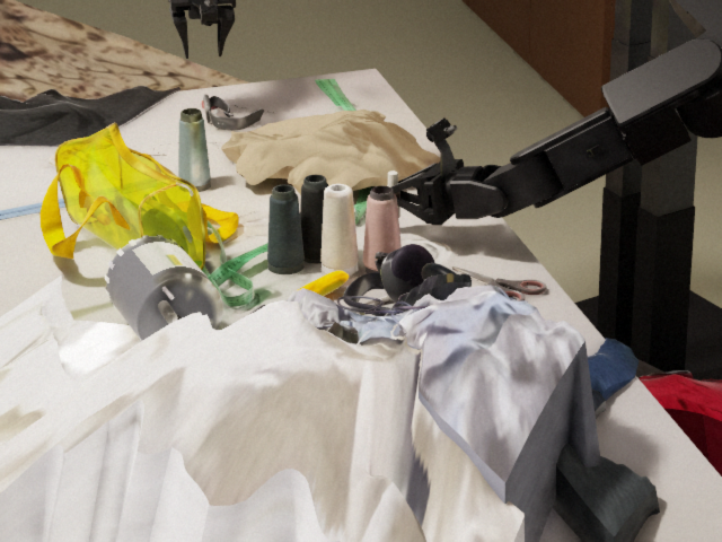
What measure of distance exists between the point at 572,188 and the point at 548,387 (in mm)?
589

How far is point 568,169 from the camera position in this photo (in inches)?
109.40

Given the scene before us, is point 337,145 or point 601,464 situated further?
point 337,145

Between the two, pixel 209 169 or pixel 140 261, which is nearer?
pixel 140 261

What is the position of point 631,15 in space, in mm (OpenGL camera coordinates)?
(433, 409, -3292)

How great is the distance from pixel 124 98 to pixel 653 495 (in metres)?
1.439

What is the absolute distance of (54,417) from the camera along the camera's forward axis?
7.595 feet

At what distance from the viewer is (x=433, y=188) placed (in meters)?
2.838

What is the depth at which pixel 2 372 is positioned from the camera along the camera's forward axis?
2.516m

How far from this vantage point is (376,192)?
9.196ft

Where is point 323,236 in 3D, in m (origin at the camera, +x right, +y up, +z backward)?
(-0.052, 0.047, -2.815)

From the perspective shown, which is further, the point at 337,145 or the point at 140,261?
the point at 337,145

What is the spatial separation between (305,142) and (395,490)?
1.112 metres

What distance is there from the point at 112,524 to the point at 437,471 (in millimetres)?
354

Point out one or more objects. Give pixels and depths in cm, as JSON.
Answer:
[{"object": "dark grey wristwatch", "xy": [240, 123], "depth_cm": 329.8}, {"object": "dark blue-grey garment", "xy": [606, 489], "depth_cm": 225.6}, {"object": "pale blue patterned garment", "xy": [484, 388], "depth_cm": 223.5}, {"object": "clear yellow bag", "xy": [115, 176], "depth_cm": 279.1}]

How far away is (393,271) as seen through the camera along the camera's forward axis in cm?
271.2

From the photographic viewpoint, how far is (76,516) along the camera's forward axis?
85.42 inches

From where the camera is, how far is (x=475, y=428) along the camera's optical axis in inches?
85.32
